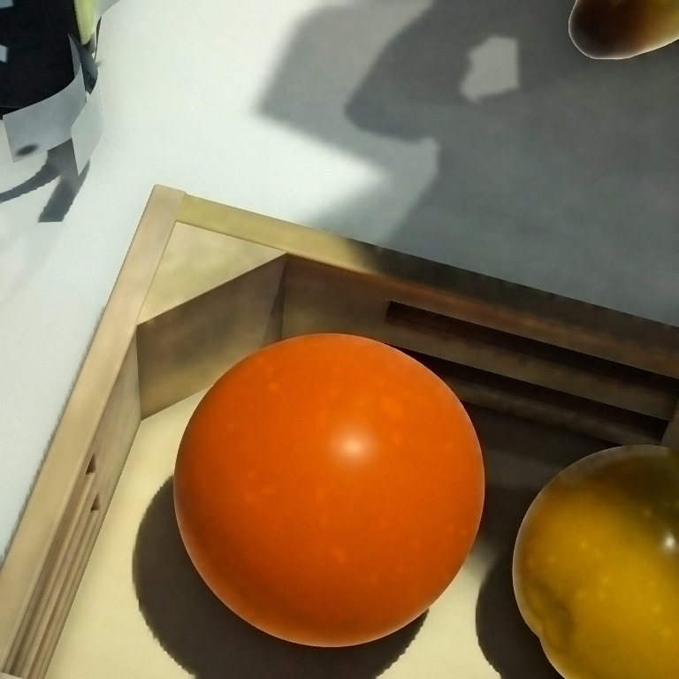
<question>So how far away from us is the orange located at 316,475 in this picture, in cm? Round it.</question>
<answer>44</answer>
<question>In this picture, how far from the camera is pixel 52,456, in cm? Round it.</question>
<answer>46</answer>
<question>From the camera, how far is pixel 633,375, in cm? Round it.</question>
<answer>50</answer>
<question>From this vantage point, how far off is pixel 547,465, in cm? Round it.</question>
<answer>52</answer>
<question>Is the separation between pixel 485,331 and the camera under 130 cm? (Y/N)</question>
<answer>Y</answer>
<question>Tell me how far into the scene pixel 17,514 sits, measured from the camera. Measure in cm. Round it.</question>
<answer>51</answer>
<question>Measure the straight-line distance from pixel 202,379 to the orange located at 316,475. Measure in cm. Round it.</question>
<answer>9</answer>
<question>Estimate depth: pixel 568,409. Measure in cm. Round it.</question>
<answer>52</answer>
